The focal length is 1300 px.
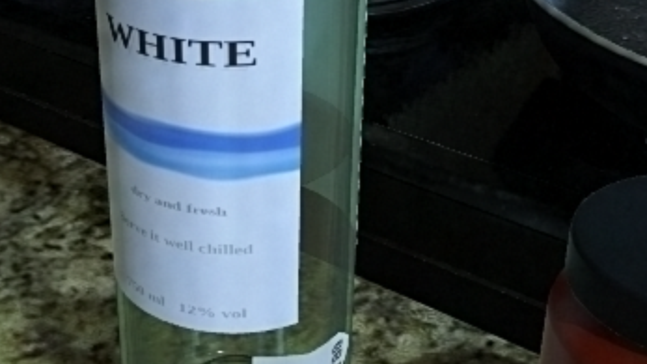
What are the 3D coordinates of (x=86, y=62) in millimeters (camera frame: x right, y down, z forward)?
(-106, -54, 578)

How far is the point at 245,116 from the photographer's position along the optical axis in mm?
339

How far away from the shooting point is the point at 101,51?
355 millimetres

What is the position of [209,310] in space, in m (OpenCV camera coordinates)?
(-0.033, 0.037, 0.371)

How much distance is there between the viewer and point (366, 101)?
1.815 ft

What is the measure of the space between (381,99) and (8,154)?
0.595 ft

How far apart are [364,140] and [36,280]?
143mm

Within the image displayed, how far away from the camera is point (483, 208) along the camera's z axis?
47.8cm

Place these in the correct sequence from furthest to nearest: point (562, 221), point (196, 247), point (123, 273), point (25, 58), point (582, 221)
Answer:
1. point (25, 58)
2. point (562, 221)
3. point (123, 273)
4. point (196, 247)
5. point (582, 221)

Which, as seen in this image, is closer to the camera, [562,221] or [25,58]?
[562,221]

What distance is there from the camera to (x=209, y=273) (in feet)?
1.197

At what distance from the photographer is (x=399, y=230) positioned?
50.7cm

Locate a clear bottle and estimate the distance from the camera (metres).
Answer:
(267, 193), 0.353 metres

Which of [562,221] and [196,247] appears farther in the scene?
[562,221]

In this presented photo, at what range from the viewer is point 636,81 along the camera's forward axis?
472 mm

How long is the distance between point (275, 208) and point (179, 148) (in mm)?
32

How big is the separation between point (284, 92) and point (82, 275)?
0.692ft

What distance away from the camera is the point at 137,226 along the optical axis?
36.9cm
